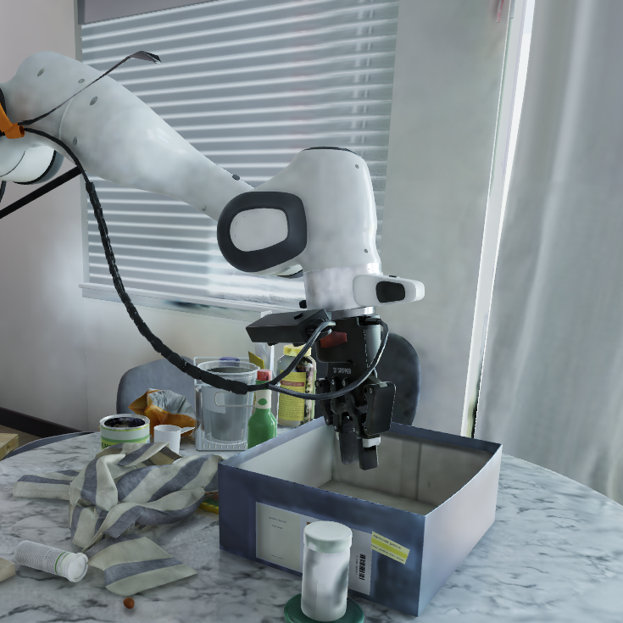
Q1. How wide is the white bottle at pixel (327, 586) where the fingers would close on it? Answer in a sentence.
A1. The estimated width of the white bottle at pixel (327, 586) is 47 millimetres.

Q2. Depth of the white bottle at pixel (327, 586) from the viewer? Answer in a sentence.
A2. Relative to the camera, the white bottle at pixel (327, 586) sits at a depth of 710 millimetres.

